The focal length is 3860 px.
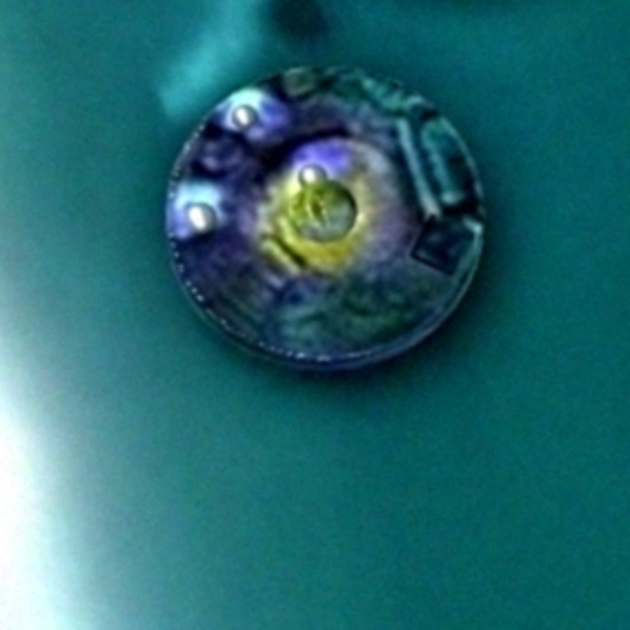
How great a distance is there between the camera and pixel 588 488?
48.2cm

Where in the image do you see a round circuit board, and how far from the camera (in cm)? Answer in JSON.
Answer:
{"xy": [341, 277], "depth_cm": 48.7}

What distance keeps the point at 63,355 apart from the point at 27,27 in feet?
0.151

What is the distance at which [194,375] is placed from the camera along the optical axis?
0.488m

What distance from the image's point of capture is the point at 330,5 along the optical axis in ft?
1.658

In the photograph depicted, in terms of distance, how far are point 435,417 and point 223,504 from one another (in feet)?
0.094

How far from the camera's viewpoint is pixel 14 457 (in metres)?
0.485

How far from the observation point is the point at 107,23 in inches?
19.90

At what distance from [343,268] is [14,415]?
4.6 cm

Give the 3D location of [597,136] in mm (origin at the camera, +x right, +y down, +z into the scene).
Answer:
(36, -23, 498)

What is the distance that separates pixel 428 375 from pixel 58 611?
0.055 m

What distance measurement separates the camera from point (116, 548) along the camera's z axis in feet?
1.577

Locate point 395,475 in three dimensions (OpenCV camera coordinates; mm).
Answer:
(10, 20, 483)

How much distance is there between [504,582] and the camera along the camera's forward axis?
1.568 feet

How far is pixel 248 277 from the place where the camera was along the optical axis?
488 mm
